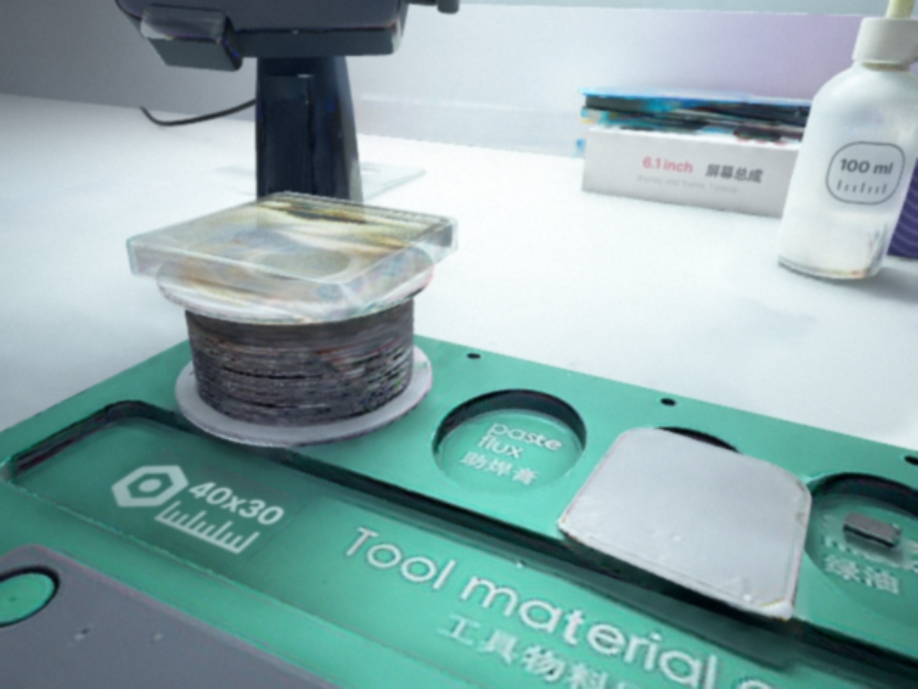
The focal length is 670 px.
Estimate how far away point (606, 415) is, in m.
0.14
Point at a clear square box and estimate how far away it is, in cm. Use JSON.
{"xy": [235, 254], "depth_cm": 12.1}
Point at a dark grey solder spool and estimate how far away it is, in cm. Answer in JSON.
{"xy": [247, 376], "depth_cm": 12.5}
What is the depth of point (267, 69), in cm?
22.8
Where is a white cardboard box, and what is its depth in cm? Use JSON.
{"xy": [656, 164], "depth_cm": 40.6}
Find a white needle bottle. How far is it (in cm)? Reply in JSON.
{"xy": [881, 128], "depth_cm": 26.4}
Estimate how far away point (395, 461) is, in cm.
12.3
